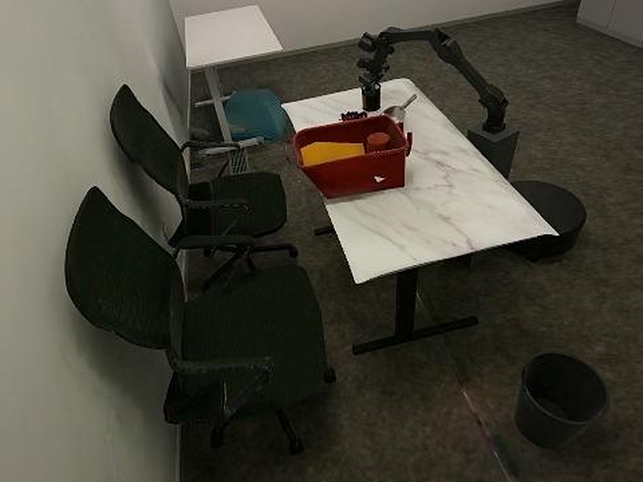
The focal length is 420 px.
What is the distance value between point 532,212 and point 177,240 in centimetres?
140.3

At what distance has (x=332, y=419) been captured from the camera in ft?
5.346

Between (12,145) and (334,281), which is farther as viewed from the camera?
(334,281)

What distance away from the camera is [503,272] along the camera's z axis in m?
2.086

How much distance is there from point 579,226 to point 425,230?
1.111 m

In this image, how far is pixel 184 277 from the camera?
7.222 ft

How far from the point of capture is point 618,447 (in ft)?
4.799

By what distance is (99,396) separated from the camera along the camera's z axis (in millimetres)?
1080

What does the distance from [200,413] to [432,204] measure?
97.9cm

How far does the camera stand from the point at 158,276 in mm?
1315

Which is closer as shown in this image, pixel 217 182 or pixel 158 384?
pixel 158 384

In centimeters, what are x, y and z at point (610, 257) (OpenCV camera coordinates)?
(142.6, 8.3, 208.8)

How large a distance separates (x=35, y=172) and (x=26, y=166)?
0.036 metres

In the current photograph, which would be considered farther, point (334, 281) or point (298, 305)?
point (334, 281)

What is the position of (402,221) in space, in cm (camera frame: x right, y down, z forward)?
(25.9, -6.2, 134.7)

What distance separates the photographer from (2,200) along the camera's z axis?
0.864 meters

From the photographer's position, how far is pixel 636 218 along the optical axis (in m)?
2.266
